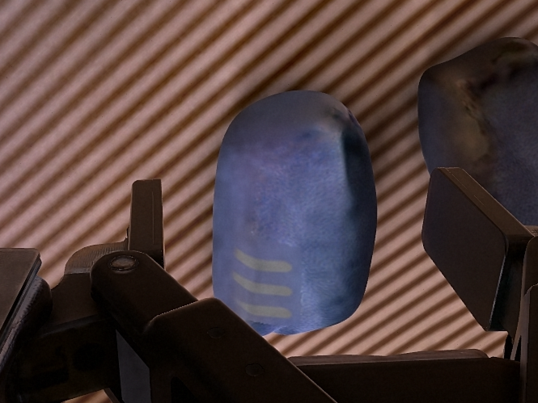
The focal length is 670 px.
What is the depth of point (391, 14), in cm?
22.8
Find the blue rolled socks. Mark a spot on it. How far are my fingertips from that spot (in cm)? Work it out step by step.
Where the fingertips would meet: at (290, 198), depth ≈ 17.0 cm
Blue rolled socks: at (311, 270), depth ≈ 22.1 cm
Forward = object depth - fingertip depth = 22.1 - 17.0 = 5.1 cm
Right of the fingertips ≈ 1.5 cm
Down from the fingertips ≈ 2.3 cm
Distance = √(forward² + right² + down²) = √(5.1² + 1.5² + 2.3²) = 5.8 cm
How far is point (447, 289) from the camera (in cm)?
27.7
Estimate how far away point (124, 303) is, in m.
0.107
